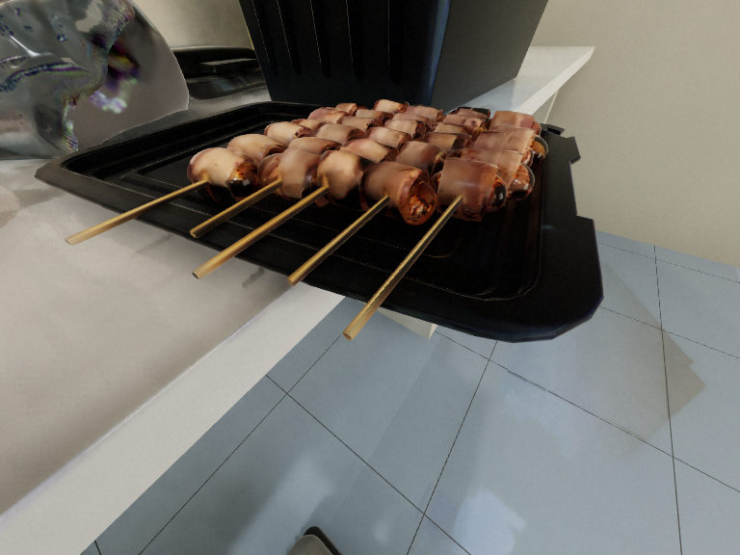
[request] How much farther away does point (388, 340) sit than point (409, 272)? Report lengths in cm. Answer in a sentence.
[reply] Along the depth axis, point (388, 340) lies beyond point (409, 272) by 97.6cm.
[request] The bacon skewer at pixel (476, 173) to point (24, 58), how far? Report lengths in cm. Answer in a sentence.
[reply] A string stretched from the bacon skewer at pixel (476, 173) to point (24, 58) would measure 43.8cm.
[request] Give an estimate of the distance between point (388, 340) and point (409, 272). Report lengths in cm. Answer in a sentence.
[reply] Measured in 3D, the distance from point (388, 340) to point (409, 272) is 101.7cm.
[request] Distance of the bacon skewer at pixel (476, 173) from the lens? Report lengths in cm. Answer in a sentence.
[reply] The camera sees the bacon skewer at pixel (476, 173) at a depth of 15.2cm.
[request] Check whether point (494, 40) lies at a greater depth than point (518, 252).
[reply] yep
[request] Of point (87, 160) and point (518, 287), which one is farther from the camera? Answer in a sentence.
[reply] For point (518, 287) versus point (87, 160), the deeper object is point (87, 160).
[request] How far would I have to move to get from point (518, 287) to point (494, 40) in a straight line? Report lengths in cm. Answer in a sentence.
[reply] In the real scene, point (518, 287) and point (494, 40) are separated by 49.3cm, point to point.
